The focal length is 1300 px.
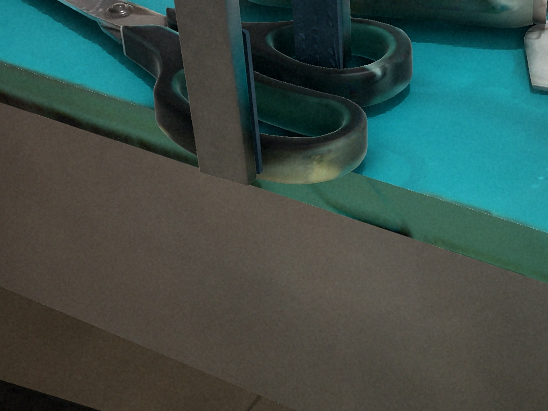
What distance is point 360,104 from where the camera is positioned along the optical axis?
1.518 feet

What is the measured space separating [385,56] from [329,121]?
0.129ft

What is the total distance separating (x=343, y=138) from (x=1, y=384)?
903 mm

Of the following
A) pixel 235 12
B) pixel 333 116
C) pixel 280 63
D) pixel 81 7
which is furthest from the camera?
pixel 81 7

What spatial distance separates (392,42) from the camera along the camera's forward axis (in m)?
0.47

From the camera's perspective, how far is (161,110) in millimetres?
456

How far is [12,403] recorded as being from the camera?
123.7 cm

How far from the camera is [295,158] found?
42.4 cm

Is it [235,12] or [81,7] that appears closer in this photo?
[235,12]

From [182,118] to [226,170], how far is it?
1.19 inches

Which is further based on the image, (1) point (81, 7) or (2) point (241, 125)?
(1) point (81, 7)

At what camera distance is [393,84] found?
464 mm

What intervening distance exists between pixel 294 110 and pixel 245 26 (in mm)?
60

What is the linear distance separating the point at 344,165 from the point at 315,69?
0.05 m

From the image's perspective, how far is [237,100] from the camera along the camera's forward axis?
40.6cm

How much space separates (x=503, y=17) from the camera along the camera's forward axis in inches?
19.61

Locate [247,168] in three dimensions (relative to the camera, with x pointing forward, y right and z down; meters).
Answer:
(0.422, -0.009, -0.012)

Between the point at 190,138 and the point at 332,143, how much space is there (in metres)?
0.05

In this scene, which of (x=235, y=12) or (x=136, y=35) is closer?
(x=235, y=12)

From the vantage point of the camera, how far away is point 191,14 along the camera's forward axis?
15.55 inches

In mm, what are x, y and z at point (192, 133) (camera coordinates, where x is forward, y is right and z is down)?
(443, -28, -25)

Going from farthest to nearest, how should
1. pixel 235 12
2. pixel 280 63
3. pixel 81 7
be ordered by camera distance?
pixel 81 7
pixel 280 63
pixel 235 12

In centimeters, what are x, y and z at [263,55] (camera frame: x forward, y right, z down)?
(47.5, -0.4, -5.5)
